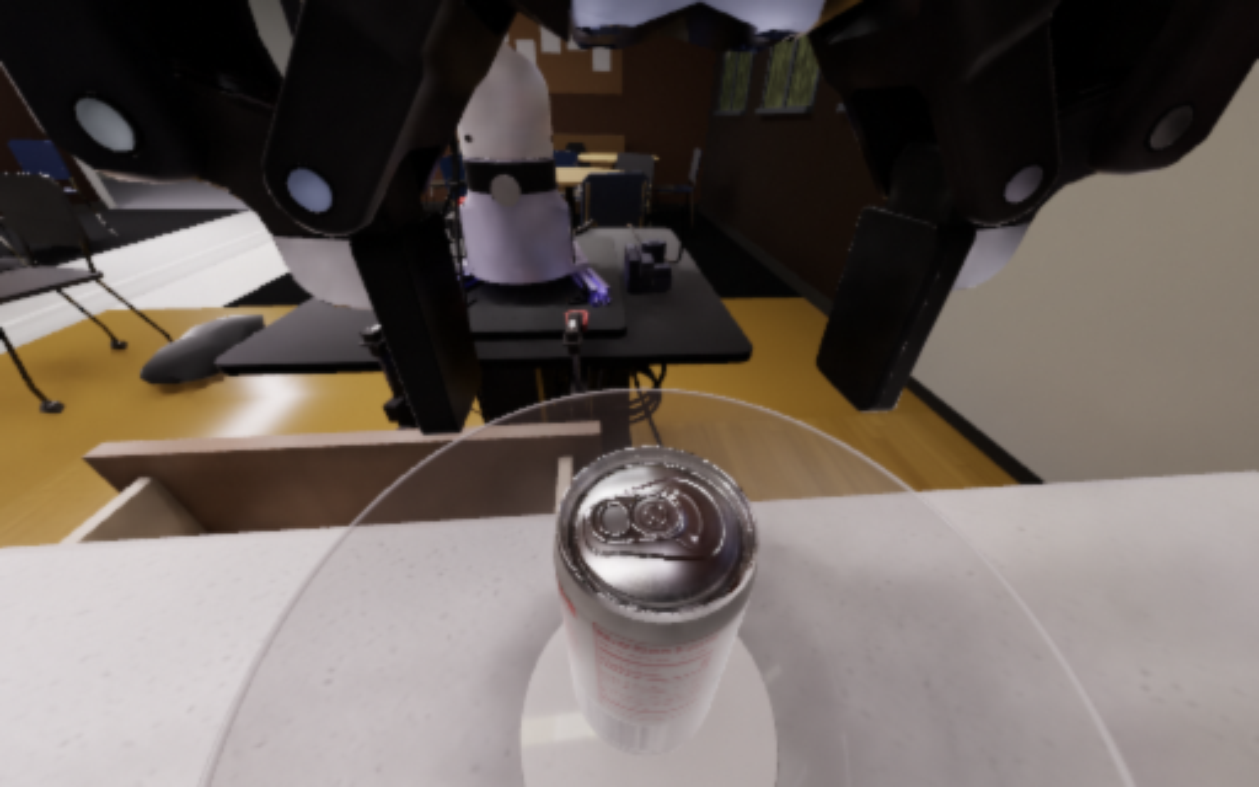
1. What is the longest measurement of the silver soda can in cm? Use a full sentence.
The object referred to as the silver soda can is roughly 10.3 cm long.
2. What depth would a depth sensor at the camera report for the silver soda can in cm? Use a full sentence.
Looking through the camera, the silver soda can is about 9.4 cm away.
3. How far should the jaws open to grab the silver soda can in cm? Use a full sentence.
The physical width of the silver soda can comes out to 4.7 cm.
